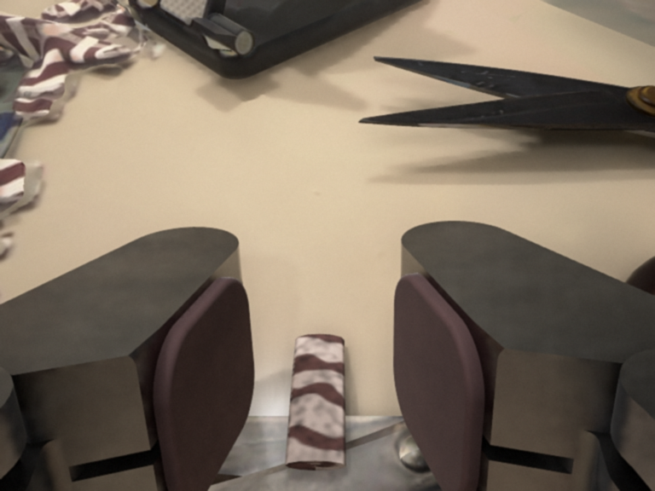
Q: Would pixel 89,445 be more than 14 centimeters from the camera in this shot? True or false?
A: false
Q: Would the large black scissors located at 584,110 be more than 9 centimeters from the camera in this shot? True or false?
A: true
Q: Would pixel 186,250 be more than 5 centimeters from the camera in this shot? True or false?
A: true
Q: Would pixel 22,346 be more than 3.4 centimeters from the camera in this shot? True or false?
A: true
